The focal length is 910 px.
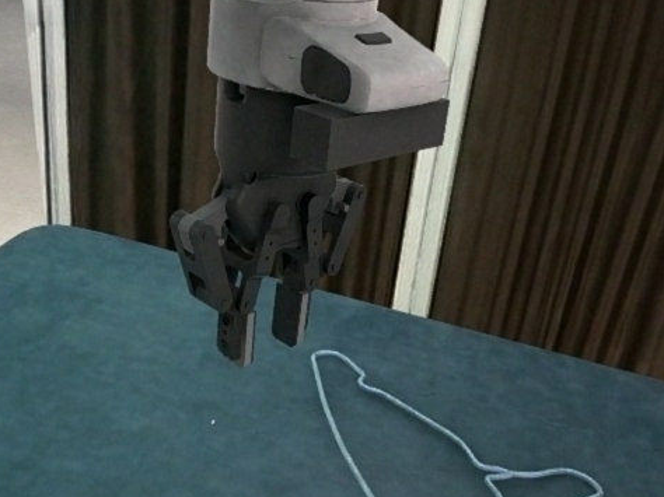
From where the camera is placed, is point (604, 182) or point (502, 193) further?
point (502, 193)

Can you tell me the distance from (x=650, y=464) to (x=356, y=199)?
43.4 cm

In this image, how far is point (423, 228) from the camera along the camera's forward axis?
1.253m

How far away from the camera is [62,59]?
1292 mm

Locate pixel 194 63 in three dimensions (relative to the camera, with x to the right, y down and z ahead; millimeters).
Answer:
(-189, -254, 1243)

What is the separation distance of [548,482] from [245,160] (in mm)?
455

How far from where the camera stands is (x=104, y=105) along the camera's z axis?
4.311 ft

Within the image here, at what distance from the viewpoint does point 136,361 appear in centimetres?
87.5

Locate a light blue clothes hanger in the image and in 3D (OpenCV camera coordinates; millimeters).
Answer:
(507, 473), at (145, 186, 766)

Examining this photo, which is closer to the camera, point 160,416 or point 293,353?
point 160,416

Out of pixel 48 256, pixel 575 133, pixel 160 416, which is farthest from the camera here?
pixel 575 133

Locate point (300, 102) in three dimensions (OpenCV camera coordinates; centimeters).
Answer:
(-1.6, -7.5, 46.6)

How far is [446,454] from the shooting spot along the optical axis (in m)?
0.805

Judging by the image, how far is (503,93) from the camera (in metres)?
1.132

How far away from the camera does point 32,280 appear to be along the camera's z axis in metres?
0.981

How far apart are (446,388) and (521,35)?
455 millimetres

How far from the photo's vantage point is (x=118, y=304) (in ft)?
3.141

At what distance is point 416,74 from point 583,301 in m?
0.793
